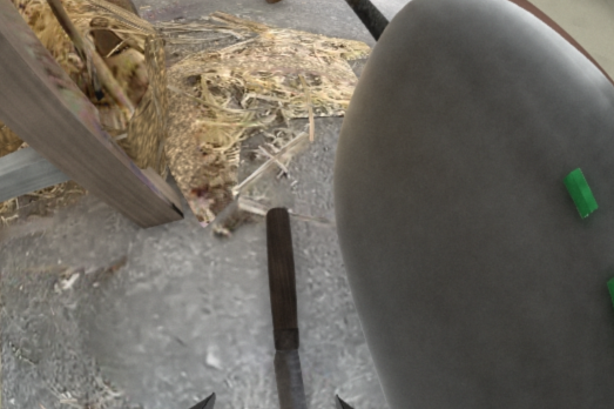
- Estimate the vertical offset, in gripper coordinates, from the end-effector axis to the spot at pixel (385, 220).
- For the arm to point straight at the spot at pixel (385, 220), its up/down shift in the gripper's own frame is 3.6 inches up.
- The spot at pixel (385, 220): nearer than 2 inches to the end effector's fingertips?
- no
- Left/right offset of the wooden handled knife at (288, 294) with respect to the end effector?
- From here, 0.3 inches right.
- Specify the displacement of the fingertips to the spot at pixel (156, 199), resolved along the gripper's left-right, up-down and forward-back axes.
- Looks like 4.6 inches left, 4.5 inches up and 4.8 inches forward.
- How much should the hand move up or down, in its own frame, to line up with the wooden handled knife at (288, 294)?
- The TCP, moving up or down in the gripper frame to center on the wooden handled knife at (288, 294), needs to go 1.1 inches up.
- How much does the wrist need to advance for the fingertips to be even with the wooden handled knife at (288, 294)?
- About 5.0 inches along the axis.
